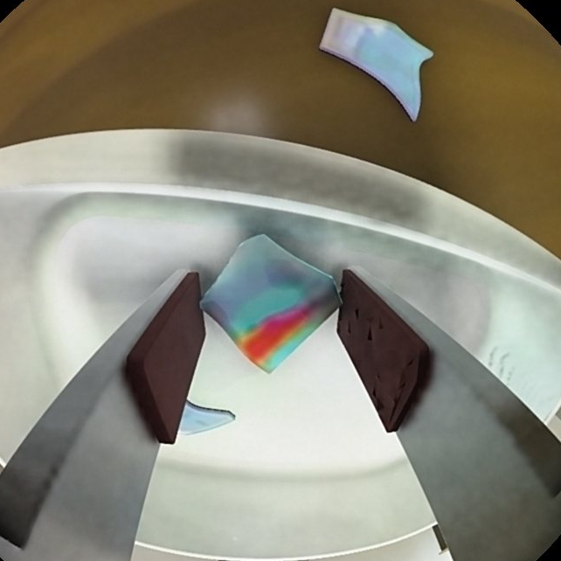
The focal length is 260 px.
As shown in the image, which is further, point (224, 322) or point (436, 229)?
point (224, 322)

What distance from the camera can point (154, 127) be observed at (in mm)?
75

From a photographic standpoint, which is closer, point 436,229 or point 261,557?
point 436,229

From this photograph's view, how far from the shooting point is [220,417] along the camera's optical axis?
0.359ft

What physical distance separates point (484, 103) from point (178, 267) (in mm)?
155

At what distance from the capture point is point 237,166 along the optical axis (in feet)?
0.078

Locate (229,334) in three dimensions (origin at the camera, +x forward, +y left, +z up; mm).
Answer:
(76, 15, -16)

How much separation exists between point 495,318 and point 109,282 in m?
0.181

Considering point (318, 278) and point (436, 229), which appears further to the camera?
point (318, 278)

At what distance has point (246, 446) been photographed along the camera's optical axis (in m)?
0.123

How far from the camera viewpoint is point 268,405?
112 millimetres

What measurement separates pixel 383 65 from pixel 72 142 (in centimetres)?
10.2

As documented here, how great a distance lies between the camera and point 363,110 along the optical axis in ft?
0.258

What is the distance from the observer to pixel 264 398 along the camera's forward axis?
0.111 metres

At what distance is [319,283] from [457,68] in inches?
4.69

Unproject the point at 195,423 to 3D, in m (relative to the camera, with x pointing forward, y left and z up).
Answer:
(0.110, 0.041, -0.070)

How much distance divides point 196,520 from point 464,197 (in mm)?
204

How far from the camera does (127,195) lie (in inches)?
2.90

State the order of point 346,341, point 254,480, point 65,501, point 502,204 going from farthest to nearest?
1. point 254,480
2. point 502,204
3. point 346,341
4. point 65,501

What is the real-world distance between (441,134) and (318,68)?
0.056 metres

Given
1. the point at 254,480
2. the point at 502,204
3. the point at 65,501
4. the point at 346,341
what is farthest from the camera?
the point at 254,480

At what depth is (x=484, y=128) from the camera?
81 millimetres

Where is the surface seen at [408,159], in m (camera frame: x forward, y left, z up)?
(0.086, -0.050, 0.047)
